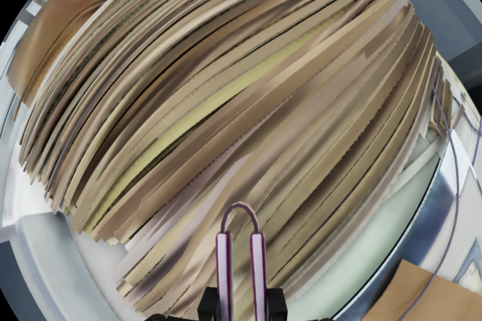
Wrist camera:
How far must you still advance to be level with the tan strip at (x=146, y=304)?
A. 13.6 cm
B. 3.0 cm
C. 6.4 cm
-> B.
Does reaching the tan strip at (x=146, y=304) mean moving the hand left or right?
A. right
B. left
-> B.
